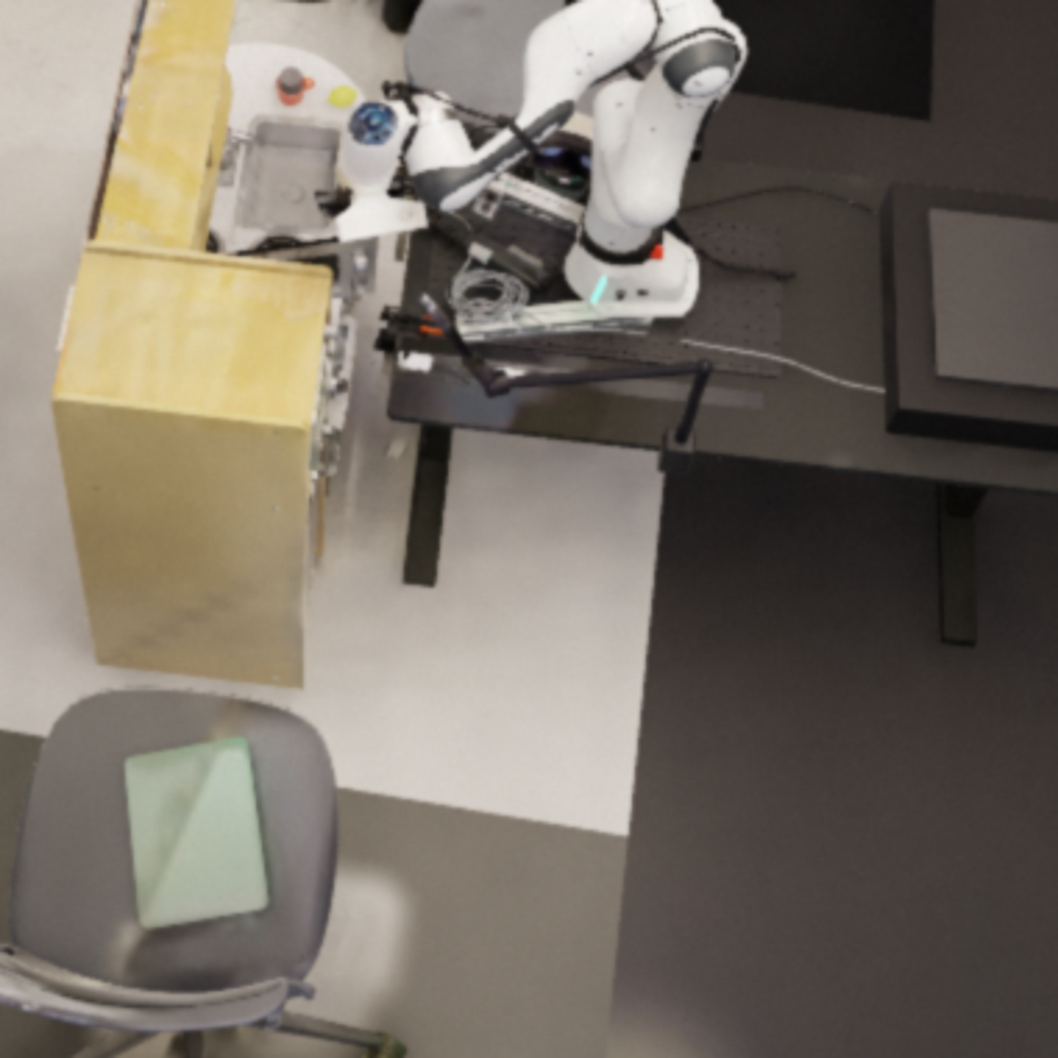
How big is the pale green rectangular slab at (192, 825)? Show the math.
Real size ≈ 26.4 cm
Edges: (182, 746), (205, 918)
Size in the image = sqrt((205 - 182)^2 + (918 - 746)^2) = 174 px
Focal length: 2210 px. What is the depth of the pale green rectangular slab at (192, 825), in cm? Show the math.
Distance = focal length * real size / size in the image = 2210 * 26.4 / 174 = 335.3 cm
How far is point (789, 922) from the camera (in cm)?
388.1
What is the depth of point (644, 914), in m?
3.881
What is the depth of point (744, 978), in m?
3.826
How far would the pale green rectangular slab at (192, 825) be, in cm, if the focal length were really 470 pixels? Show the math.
Distance = focal length * real size / size in the image = 470 * 26.4 / 174 = 71.3 cm
